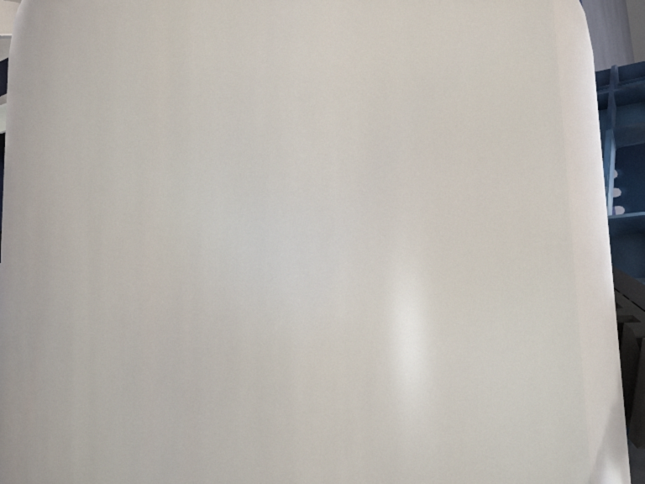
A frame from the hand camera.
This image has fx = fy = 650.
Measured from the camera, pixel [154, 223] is 5.1 cm away.
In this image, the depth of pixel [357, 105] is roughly 5.0 cm.
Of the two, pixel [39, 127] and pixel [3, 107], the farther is pixel [3, 107].
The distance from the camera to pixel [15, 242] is 6.1 cm.
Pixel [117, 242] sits 5.2 cm from the camera.
